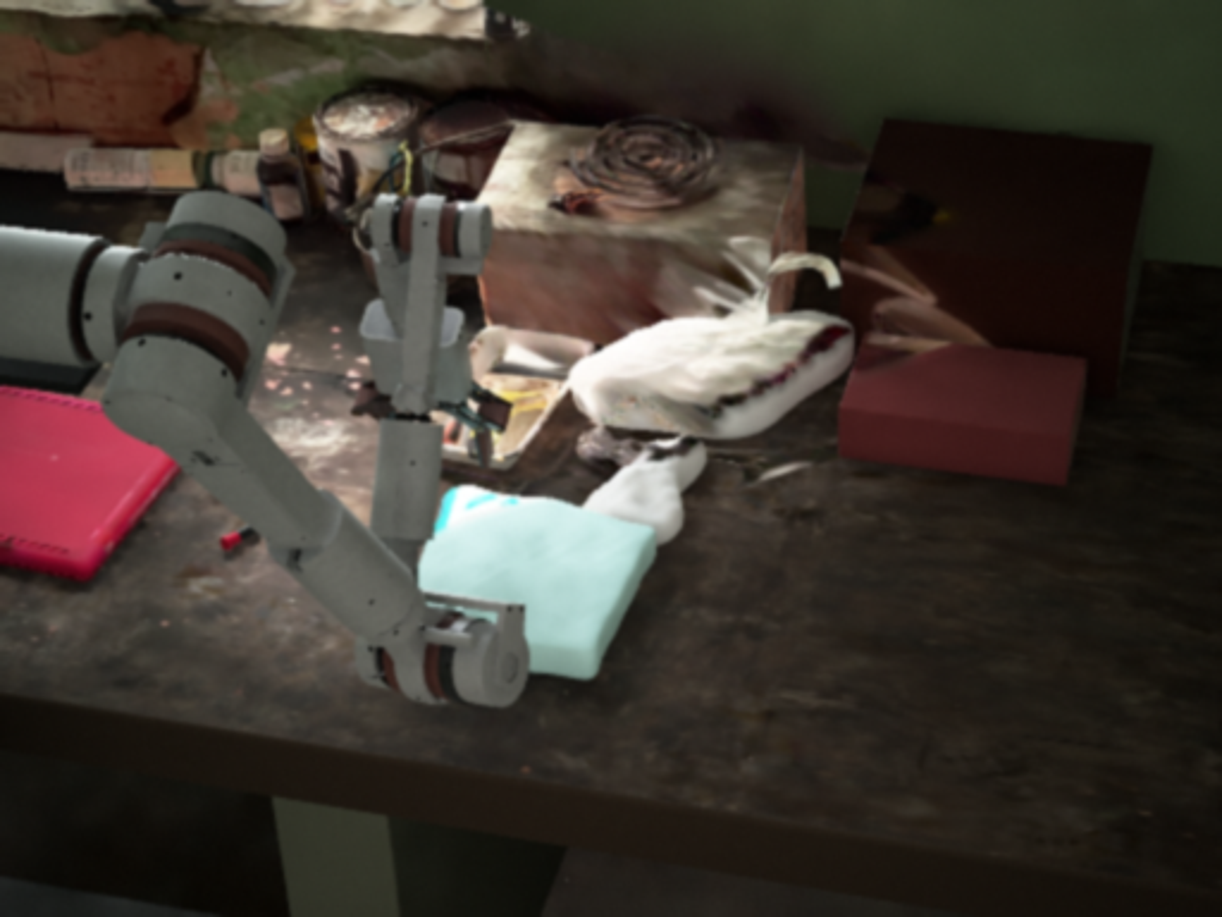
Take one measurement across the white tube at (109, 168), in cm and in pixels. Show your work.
Real size ~ 9.5 cm
Opposite edges: (65, 168), (145, 168)
Size in pixels = 145 - 65 = 80 px
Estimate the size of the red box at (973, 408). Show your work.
Real size ~ 22.2 cm
Opposite edges: (845, 393), (1078, 422)
Size in pixels = sqrt((1078 - 845)**2 + (422 - 393)**2) = 235 px
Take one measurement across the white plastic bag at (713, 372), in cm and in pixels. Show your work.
Real size ~ 24.7 cm
Opposite edges: (613, 425), (825, 314)
Size in pixels = sqrt((825 - 613)**2 + (425 - 314)**2) = 239 px
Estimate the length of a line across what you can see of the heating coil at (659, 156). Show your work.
Real size ~ 14.7 cm
Opposite edges: (570, 166), (713, 151)
Size in pixels = sqrt((713 - 570)**2 + (166 - 151)**2) = 144 px
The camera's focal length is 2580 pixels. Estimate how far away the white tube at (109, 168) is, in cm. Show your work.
Distance = focal length * real size / size in pixels = 2580 * 9.5 / 80 = 306.4 cm
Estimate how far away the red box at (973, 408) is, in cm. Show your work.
Distance = focal length * real size / size in pixels = 2580 * 22.2 / 235 = 243.7 cm
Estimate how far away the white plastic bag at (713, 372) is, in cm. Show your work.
Distance = focal length * real size / size in pixels = 2580 * 24.7 / 239 = 266.6 cm
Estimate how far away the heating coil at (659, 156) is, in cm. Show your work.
Distance = focal length * real size / size in pixels = 2580 * 14.7 / 144 = 263.4 cm
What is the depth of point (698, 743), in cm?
218.2
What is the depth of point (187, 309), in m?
1.78
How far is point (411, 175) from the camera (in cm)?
280.5
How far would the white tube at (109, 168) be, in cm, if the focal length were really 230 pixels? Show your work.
Distance = focal length * real size / size in pixels = 230 * 9.5 / 80 = 27.3 cm
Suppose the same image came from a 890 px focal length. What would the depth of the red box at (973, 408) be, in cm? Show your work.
Distance = focal length * real size / size in pixels = 890 * 22.2 / 235 = 84.1 cm
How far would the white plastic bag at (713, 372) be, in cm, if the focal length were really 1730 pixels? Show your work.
Distance = focal length * real size / size in pixels = 1730 * 24.7 / 239 = 178.8 cm
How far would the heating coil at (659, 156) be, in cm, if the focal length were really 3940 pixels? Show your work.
Distance = focal length * real size / size in pixels = 3940 * 14.7 / 144 = 402.2 cm
